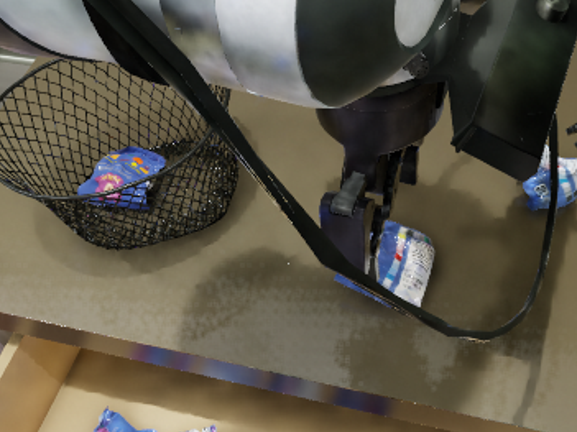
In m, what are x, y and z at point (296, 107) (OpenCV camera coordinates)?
(0.010, -0.101, 0.684)

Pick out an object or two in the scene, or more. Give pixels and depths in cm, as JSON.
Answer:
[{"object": "black basket", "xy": [46, 199], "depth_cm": 50.2}]

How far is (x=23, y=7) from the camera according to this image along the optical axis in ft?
0.817

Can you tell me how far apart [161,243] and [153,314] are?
7.1cm

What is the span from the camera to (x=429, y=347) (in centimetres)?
50.4

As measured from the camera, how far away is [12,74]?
42.60 inches

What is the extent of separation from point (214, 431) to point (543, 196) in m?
0.371

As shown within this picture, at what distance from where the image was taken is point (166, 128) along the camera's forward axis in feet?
2.268

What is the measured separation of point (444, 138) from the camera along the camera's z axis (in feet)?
2.075

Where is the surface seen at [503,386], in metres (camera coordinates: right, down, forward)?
(0.157, 0.124, 0.475)

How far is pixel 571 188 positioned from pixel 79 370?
1.707 feet

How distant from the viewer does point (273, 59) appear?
0.720 ft

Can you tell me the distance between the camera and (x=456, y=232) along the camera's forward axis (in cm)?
56.6

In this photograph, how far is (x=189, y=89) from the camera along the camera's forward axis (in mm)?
226
